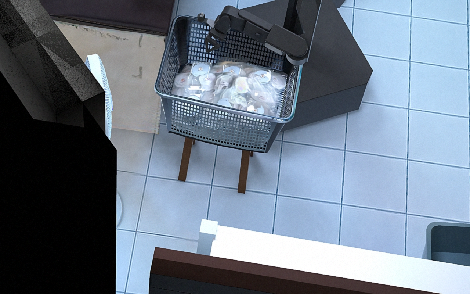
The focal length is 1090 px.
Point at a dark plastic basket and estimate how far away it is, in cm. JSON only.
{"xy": [292, 71], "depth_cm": 462.3}
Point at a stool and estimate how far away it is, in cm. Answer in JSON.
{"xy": [247, 153], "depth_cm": 474.7}
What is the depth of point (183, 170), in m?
4.94
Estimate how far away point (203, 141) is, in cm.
464.2
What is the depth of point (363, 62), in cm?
517.6
